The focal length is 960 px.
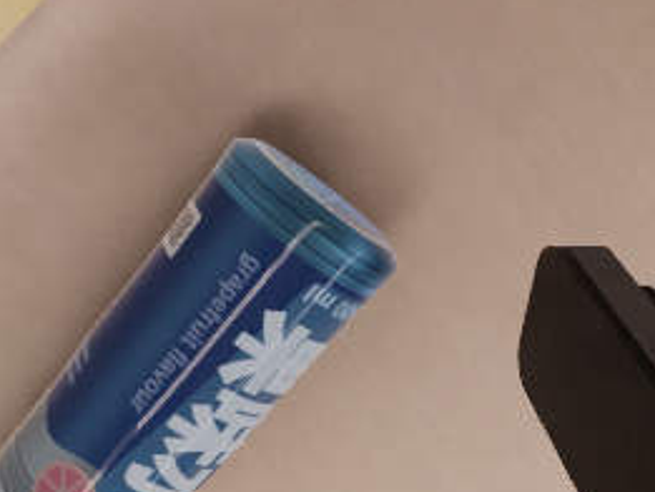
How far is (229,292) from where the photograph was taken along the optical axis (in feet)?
0.950

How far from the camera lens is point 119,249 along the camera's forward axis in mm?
340

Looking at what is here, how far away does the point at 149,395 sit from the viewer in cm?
29.5

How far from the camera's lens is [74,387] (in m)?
0.307

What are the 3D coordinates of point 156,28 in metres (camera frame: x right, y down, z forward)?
(-0.058, -0.074, 0.318)

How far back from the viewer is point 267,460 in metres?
0.384

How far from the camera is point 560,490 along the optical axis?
0.424m

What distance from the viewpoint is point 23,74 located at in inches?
12.22

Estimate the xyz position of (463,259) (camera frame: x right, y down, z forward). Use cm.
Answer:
(4.9, 0.5, 37.7)

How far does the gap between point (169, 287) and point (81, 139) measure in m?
0.067

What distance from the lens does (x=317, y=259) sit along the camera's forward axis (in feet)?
0.944

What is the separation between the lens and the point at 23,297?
33.6 centimetres

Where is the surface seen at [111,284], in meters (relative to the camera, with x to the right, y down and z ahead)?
(-0.080, 0.014, 0.343)

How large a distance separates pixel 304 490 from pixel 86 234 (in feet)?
0.459
